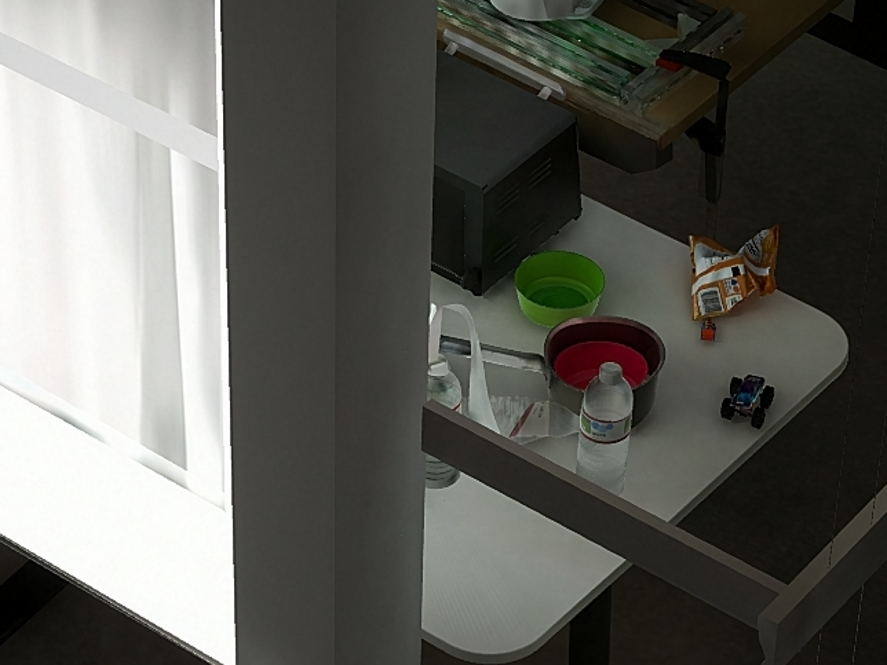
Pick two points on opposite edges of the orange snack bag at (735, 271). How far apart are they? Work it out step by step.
Physical size ≈ 11.0 cm
Endpoints: (691, 278), (775, 266)
Apparent size = √((775 − 691)² + (278 − 266)²) = 85 px
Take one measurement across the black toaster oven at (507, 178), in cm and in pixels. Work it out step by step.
Physical size ≈ 29.4 cm
Endpoints: (505, 276), (511, 59)
Apparent size = √((511 − 505)² + (276 − 59)²) = 217 px
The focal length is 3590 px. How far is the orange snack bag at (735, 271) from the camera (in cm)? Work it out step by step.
Distance from the camera = focal length × physical size / apparent size = 3590 × 11.0 / 85 = 464.6 cm
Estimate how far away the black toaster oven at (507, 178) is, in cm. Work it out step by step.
Distance from the camera = focal length × physical size / apparent size = 3590 × 29.4 / 217 = 486.4 cm
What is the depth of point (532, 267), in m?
4.74
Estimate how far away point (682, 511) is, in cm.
443.6
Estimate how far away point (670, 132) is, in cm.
508.3
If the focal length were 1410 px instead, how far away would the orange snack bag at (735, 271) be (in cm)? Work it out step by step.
Distance from the camera = focal length × physical size / apparent size = 1410 × 11.0 / 85 = 182.5 cm
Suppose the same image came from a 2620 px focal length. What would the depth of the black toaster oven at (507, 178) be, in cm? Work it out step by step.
Distance from the camera = focal length × physical size / apparent size = 2620 × 29.4 / 217 = 355.0 cm
